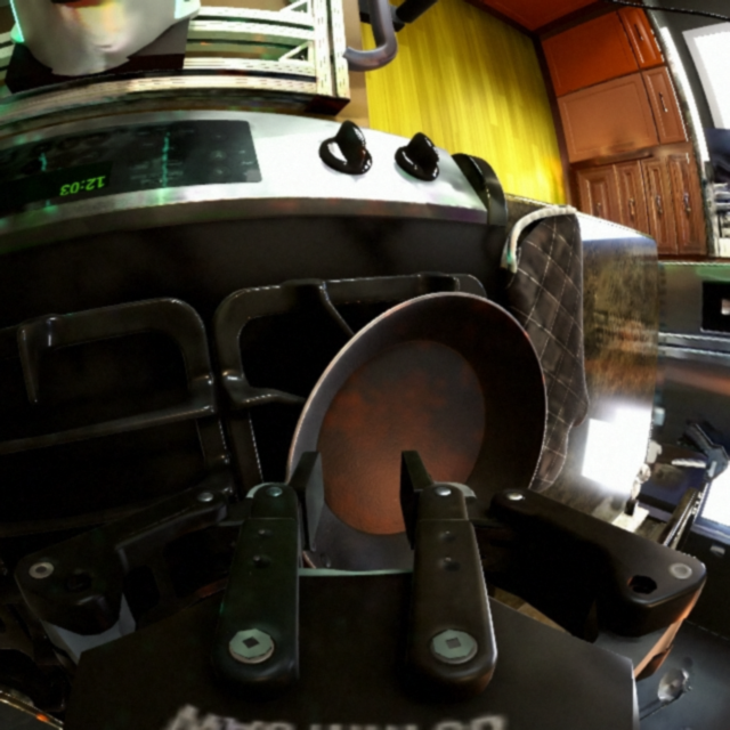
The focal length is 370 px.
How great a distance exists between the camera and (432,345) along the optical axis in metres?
0.242

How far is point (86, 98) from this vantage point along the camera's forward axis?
0.195m

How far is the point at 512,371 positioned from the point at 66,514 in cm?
34.4

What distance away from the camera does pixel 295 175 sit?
0.816ft

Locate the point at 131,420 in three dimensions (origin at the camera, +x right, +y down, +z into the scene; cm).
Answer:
(-12.2, 2.9, 16.5)

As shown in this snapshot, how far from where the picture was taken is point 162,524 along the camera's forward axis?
7.1 cm

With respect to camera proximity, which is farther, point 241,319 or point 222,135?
point 222,135

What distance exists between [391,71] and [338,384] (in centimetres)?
160.5

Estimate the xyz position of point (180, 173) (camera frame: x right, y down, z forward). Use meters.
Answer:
(-0.128, -0.133, 0.211)

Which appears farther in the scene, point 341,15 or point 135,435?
point 341,15

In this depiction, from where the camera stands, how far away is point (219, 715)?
2.8 centimetres

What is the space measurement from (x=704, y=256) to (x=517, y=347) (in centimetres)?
178.1

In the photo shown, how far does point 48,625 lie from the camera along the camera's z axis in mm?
39

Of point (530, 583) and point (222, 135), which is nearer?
point (530, 583)

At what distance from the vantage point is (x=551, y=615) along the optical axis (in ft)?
0.220

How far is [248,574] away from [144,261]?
0.712 feet

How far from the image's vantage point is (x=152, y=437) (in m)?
0.216
